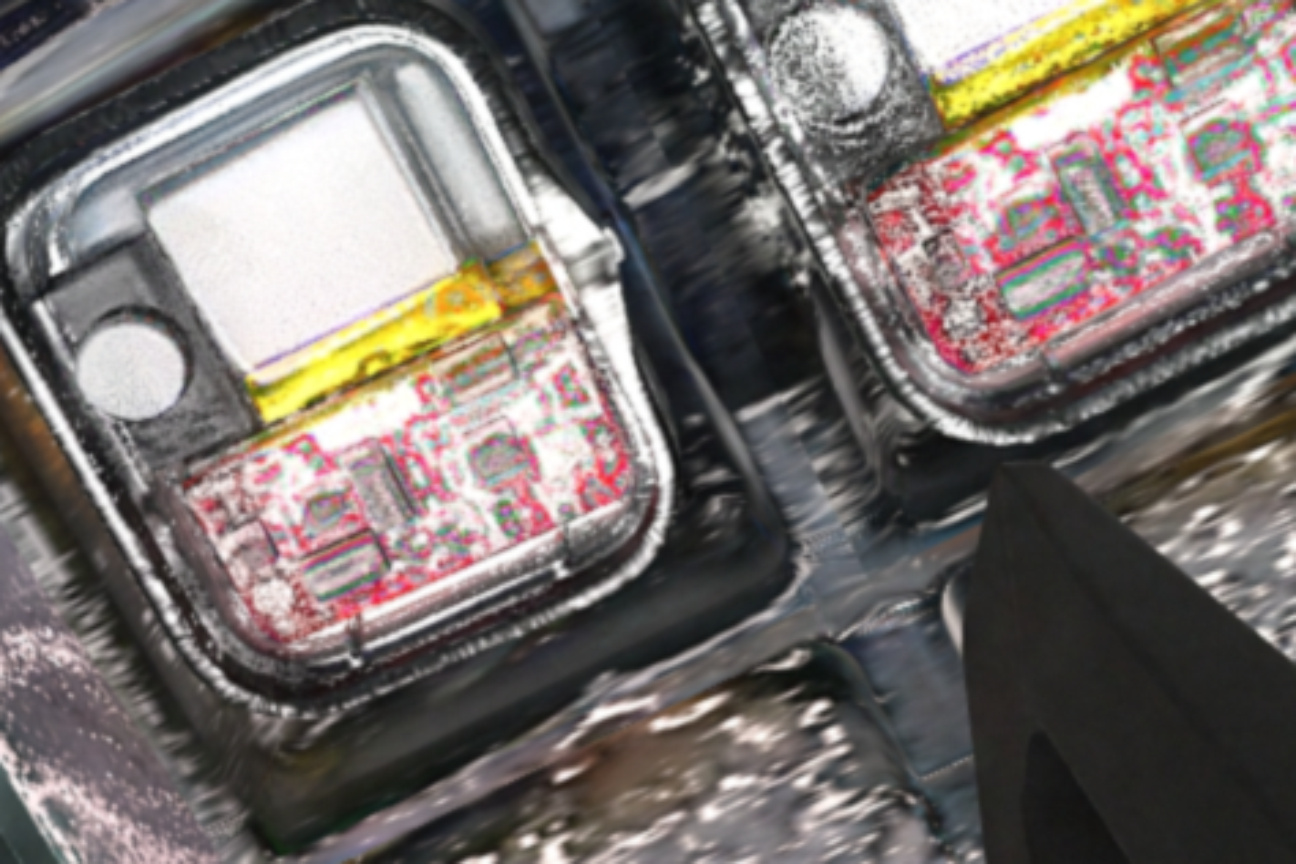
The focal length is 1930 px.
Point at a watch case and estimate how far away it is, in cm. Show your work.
Pixel: (310, 408)
Endpoints: (194, 57), (489, 647)
Apparent size = √((489 - 194)² + (647 - 57)²) = 660 px
Physical size ≈ 4.4 cm
Depth = focal length · physical size / apparent size = 1930 · 4.4 / 660 = 12.9 cm
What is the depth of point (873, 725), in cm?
13.8
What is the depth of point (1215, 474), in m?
0.135
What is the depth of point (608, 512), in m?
0.137
